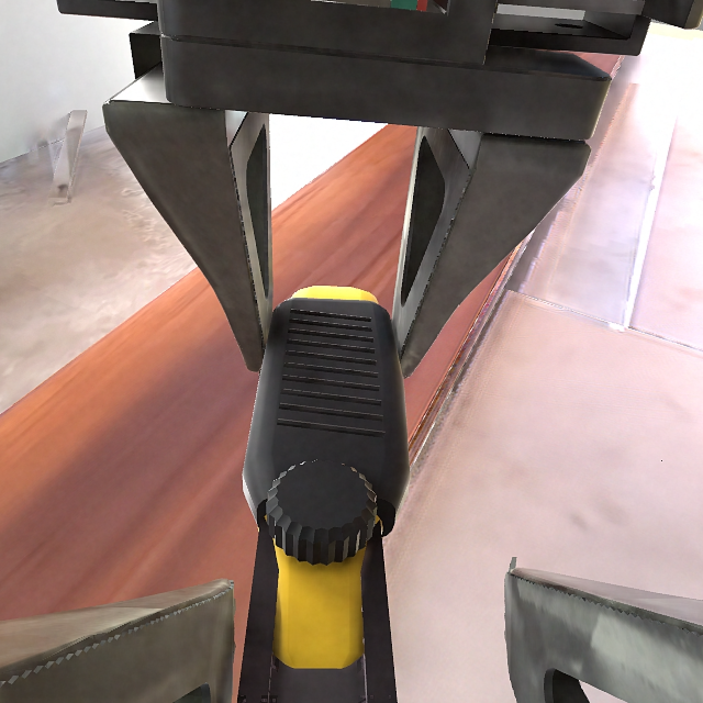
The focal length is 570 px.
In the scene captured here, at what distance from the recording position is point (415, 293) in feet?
0.431

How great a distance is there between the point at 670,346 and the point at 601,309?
5.5cm

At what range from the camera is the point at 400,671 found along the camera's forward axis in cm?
20.5

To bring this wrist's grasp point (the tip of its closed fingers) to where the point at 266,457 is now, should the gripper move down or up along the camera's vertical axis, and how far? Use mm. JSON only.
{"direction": "up", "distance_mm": 23}

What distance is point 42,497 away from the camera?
0.777 feet

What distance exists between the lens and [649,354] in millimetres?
349

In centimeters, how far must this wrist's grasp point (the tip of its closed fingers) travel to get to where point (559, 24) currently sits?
11.4

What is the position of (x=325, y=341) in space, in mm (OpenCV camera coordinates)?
(-6, -3, 140)

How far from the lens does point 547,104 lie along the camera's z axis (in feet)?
0.287

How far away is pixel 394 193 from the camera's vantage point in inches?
18.34

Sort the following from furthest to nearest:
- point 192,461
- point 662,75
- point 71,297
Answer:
1. point 71,297
2. point 662,75
3. point 192,461

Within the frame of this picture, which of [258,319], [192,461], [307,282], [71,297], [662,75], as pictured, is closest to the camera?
[258,319]

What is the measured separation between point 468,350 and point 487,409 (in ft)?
0.132

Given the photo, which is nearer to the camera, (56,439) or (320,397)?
(320,397)

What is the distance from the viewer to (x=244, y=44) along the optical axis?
0.267 feet

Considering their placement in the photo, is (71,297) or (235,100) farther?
(71,297)

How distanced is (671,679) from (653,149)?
70.4 centimetres

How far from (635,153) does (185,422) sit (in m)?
0.576

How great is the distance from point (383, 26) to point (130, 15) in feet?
0.155

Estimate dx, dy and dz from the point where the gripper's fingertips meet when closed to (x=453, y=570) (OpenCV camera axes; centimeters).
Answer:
(3.8, 4.8, 14.2)

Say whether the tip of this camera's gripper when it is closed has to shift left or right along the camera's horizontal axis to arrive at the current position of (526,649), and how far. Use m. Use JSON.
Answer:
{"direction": "right", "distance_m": 0.021}

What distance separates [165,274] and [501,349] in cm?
178.2

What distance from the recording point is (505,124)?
3.50 inches

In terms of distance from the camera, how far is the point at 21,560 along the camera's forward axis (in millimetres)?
216

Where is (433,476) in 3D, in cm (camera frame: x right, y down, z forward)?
(3.9, 5.9, 27.0)

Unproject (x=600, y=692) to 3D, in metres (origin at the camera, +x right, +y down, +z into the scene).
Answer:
(0.088, 0.121, 0.204)

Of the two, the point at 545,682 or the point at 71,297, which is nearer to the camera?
the point at 545,682
